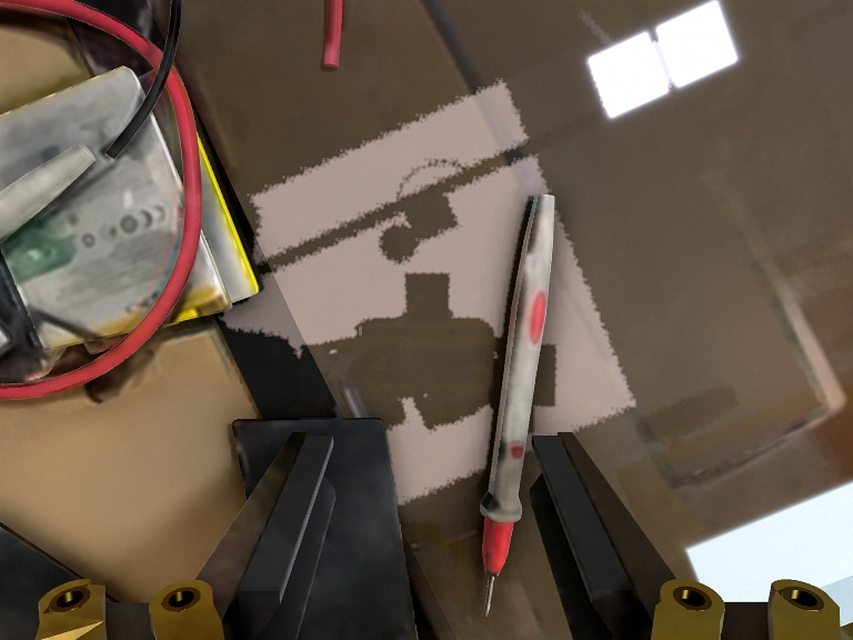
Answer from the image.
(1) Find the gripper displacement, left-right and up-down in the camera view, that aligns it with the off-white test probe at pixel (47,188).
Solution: Along its own axes, the gripper should go toward the off-white test probe at pixel (47,188) by 110 mm left and 79 mm up.
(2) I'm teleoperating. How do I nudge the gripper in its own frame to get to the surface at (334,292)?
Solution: In the end effector's own frame, reaching the surface at (334,292) takes a move of 32 mm left, 45 mm up and 30 mm forward.
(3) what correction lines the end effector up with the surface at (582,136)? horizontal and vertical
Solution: To aim the arm at the surface at (582,136), jog it 48 mm right and 94 mm up.
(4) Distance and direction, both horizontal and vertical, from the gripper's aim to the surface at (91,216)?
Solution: You point straight at the surface at (91,216) after moving 103 mm left and 70 mm up.
